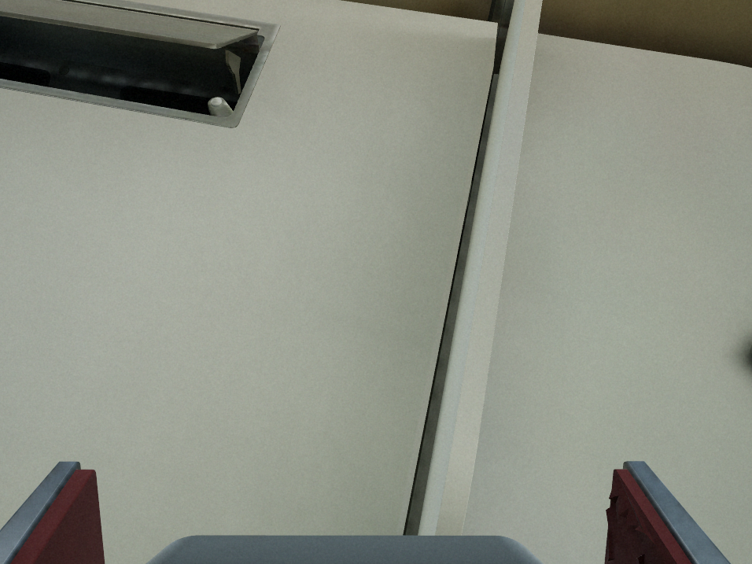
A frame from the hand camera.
Question: In this image, how far are the gripper's fingertips from point (108, 313) in cm? Round it.
Answer: 45

Question: In this image, how far are the gripper's fingertips from point (646, 382) in cm? Round it.
Answer: 43

Question: In this image, how far are the gripper's fingertips from point (514, 69) in cm? Round it.
Answer: 29

